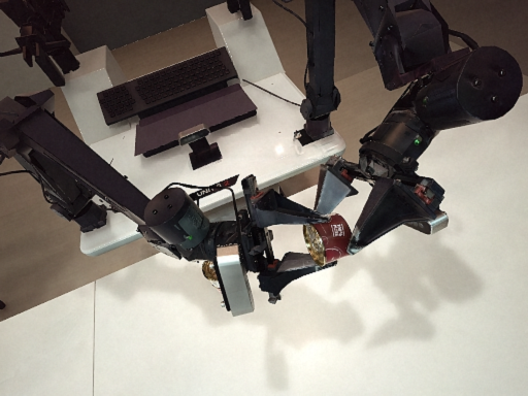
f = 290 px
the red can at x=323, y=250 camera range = 30.5 cm
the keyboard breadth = 12.5 cm
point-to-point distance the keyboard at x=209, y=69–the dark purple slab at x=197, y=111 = 16.3 cm
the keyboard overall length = 43.9 cm
